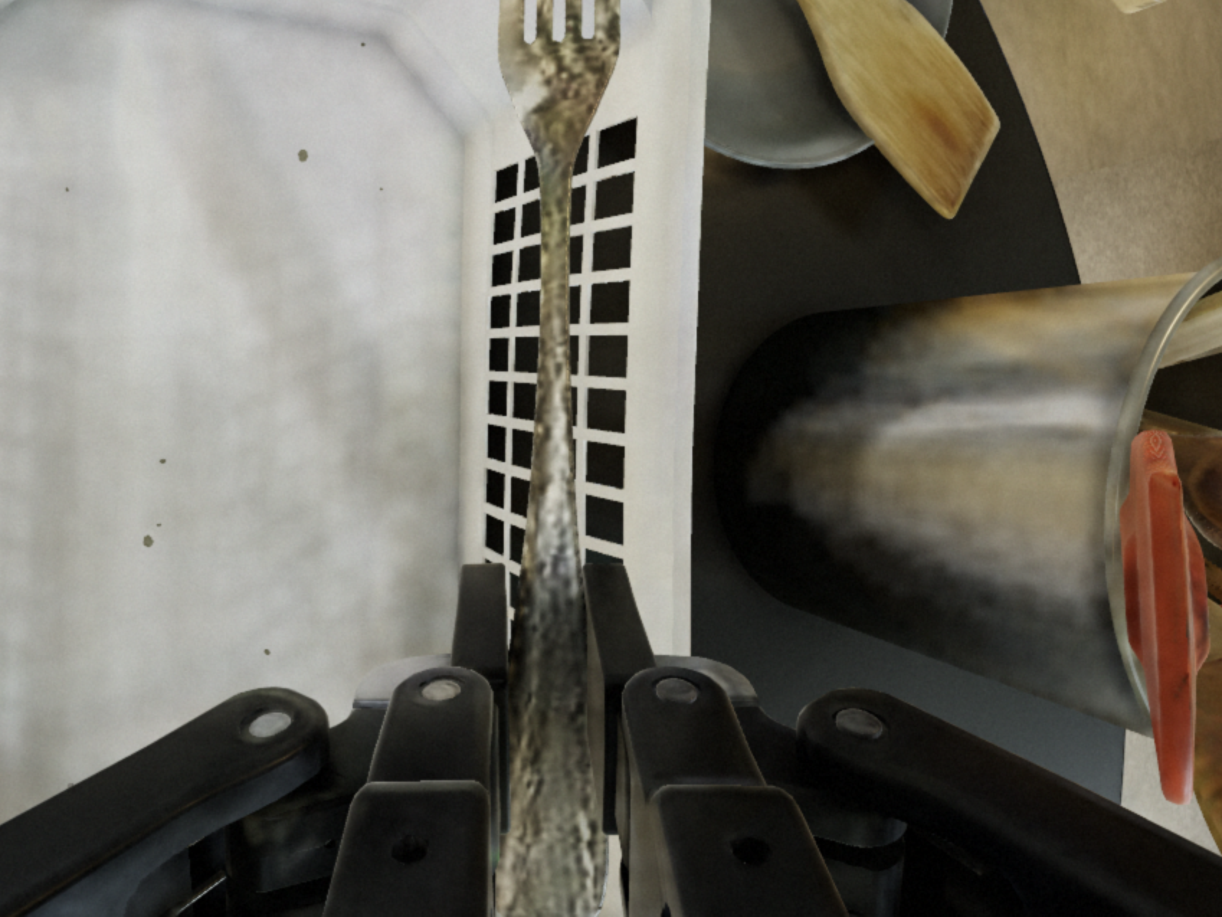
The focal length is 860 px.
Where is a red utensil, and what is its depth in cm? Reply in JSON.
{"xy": [1152, 503], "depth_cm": 11.0}
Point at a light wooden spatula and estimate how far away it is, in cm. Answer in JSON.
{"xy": [885, 32], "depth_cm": 35.2}
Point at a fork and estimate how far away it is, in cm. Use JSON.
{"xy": [573, 848], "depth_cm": 12.8}
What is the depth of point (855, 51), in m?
0.345
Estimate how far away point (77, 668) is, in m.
0.251
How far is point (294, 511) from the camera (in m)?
0.277
